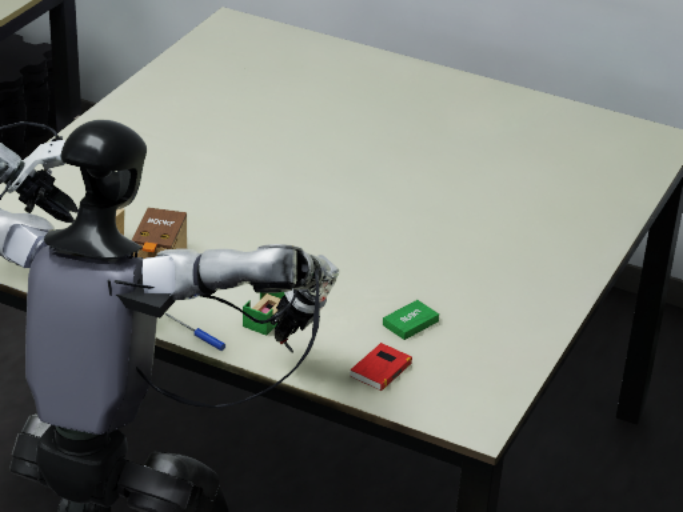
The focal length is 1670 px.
closer: point (388, 271) or point (522, 448): Point (388, 271)
distance from camera to point (679, 244): 4.3 m
viewer distance to the red book located at (375, 364): 2.9 m
viewer distance to the box lid located at (403, 326): 3.0 m
nearer the camera, point (126, 322) or point (355, 140): Point (126, 322)
